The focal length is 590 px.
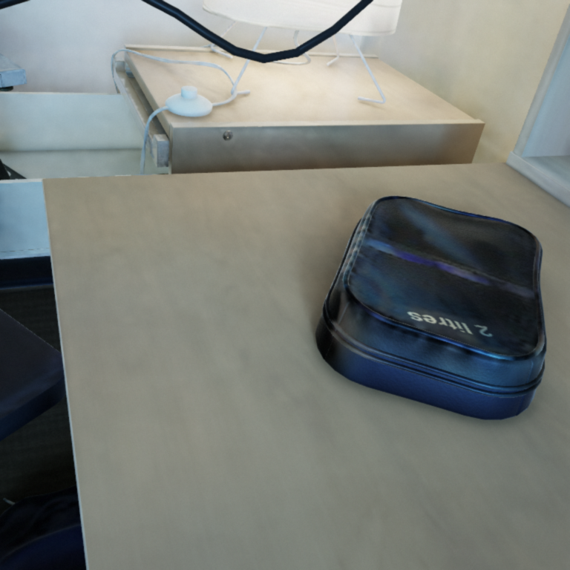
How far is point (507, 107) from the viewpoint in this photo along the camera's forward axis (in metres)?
1.12

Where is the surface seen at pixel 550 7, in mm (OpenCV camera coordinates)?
(448, -470, 1004)

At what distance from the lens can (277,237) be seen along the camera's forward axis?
0.53 metres

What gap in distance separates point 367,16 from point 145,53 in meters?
0.41

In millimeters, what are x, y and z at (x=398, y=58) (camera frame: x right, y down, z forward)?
(273, -544, 1426)

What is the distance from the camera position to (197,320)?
0.42m

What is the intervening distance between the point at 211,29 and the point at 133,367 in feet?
4.08

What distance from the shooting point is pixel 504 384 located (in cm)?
36.8

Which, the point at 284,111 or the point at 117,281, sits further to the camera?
the point at 284,111

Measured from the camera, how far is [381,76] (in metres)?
1.18

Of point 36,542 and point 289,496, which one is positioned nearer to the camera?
point 289,496

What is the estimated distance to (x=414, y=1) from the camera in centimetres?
134.7

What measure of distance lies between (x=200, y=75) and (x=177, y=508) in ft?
2.86

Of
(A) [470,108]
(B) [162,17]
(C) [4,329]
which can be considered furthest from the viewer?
(B) [162,17]

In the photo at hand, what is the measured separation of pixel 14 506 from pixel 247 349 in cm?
84.1

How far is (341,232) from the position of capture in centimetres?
55.4

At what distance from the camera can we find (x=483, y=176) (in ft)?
2.34
